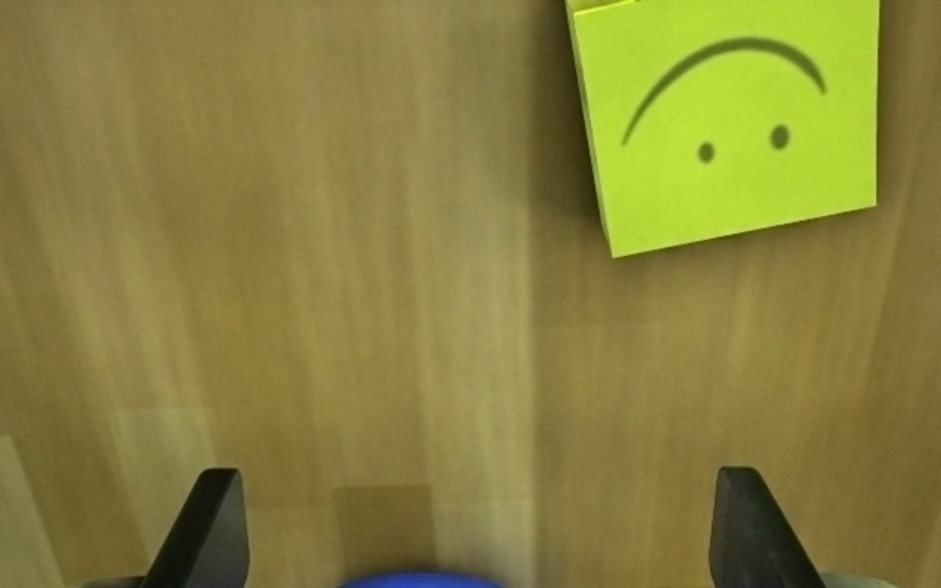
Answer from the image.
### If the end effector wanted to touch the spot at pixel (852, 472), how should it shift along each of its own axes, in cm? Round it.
right: 10 cm, down: 3 cm, forward: 6 cm

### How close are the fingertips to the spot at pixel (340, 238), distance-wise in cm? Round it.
6 cm

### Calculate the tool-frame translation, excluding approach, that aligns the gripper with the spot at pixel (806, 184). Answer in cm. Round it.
right: 6 cm, up: 5 cm

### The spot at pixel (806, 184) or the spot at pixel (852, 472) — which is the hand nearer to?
the spot at pixel (806, 184)

